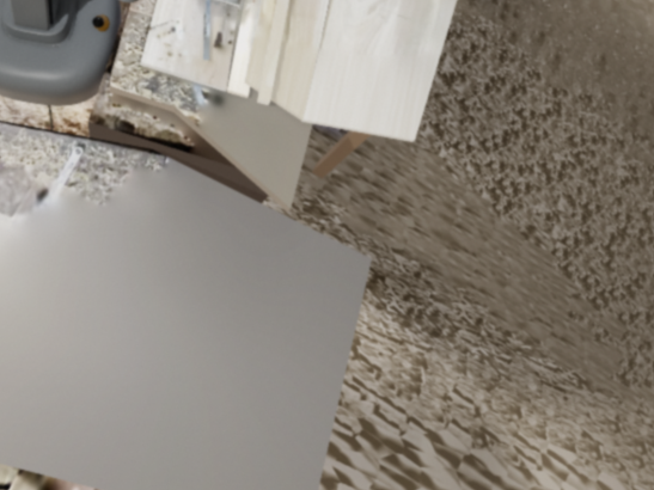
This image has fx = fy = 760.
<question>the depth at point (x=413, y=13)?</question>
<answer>Close to 2.50 meters.</answer>
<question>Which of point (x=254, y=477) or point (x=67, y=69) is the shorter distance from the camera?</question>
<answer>Point (x=254, y=477) is the nearer one.</answer>
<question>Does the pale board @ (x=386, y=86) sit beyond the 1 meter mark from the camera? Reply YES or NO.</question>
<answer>YES</answer>
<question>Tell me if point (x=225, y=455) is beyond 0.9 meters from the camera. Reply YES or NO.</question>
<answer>YES</answer>
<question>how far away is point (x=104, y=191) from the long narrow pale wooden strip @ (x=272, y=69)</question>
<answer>Estimated: 0.62 meters.</answer>
